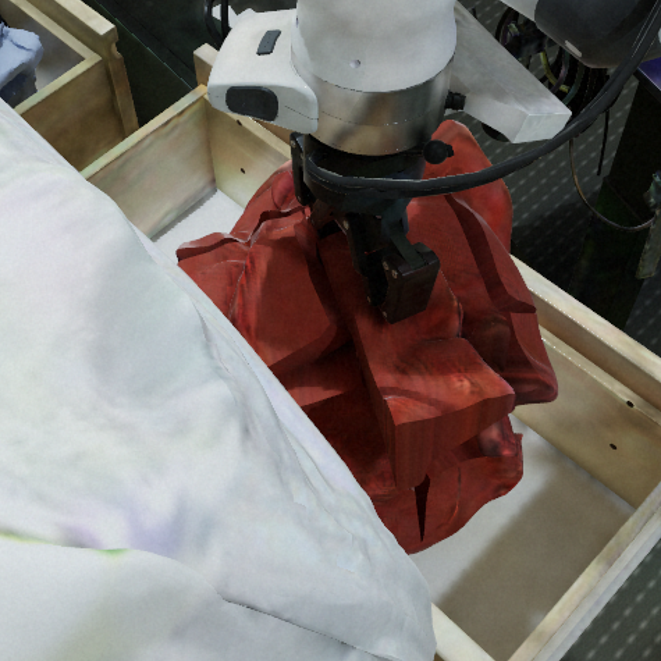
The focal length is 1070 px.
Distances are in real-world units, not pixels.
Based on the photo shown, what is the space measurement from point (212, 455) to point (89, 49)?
2.790 feet

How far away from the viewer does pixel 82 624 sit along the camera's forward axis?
0.986 ft

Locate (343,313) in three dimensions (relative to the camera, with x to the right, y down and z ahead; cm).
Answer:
(0.8, -1.1, 72.9)

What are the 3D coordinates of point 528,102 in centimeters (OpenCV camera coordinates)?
(11.1, -12.8, 60.3)

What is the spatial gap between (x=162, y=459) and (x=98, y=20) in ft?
2.73

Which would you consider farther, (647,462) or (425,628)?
(647,462)

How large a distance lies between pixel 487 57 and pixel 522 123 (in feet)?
0.18

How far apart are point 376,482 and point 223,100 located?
1.034 feet

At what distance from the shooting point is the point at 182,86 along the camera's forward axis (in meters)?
1.42

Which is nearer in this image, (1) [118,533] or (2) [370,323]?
(1) [118,533]

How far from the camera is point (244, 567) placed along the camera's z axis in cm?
34.1

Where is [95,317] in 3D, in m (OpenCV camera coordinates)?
(-0.085, -0.004, 0.381)

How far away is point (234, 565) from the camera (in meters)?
0.34

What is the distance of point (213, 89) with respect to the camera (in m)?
0.58

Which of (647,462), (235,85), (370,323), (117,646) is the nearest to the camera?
(117,646)

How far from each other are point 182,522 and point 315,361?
1.378 ft

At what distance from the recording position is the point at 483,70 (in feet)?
2.01

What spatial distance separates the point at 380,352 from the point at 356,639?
32.2 centimetres

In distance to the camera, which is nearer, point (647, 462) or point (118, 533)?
point (118, 533)

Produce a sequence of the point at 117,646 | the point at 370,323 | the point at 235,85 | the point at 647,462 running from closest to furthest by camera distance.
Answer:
the point at 117,646 < the point at 235,85 < the point at 370,323 < the point at 647,462

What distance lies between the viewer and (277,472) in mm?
368

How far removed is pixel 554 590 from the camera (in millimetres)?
948

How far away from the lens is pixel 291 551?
0.36 metres
